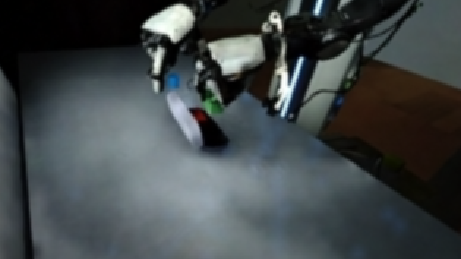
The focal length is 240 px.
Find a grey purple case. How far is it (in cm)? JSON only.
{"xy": [214, 135], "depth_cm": 56.2}
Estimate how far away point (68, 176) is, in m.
0.42
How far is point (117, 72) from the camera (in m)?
0.79
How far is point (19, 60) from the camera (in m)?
0.78
